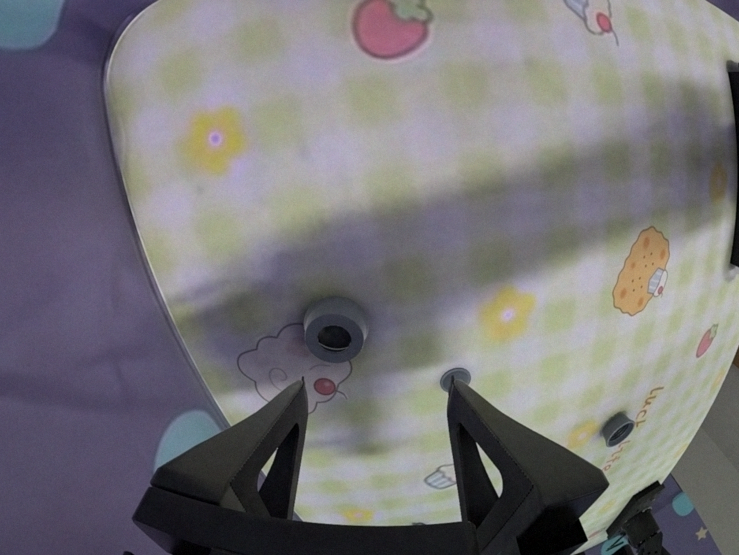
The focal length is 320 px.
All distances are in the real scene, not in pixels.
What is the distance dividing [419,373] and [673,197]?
22.0 cm

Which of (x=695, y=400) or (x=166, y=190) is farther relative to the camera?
(x=695, y=400)

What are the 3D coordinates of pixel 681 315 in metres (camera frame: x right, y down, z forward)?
(0.275, 0.034, 0.183)

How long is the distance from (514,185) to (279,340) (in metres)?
0.155

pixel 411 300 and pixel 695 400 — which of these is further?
pixel 695 400

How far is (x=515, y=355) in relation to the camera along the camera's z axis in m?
0.186

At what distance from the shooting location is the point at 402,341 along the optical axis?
0.588 feet

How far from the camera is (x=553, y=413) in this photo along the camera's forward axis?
0.211 m

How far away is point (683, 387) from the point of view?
221 mm

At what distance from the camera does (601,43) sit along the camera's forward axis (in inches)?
4.44

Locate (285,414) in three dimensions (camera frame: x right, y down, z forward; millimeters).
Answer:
(-27, 43, 93)

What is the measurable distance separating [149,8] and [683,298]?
0.432 meters

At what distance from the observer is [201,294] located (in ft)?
0.546

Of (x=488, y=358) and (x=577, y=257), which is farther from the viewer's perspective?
(x=488, y=358)

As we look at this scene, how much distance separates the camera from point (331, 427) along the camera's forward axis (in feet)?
0.675

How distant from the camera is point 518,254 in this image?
0.161 m

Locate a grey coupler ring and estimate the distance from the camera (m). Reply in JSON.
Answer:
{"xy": [620, 433], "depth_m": 0.221}

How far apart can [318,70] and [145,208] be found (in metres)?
0.120
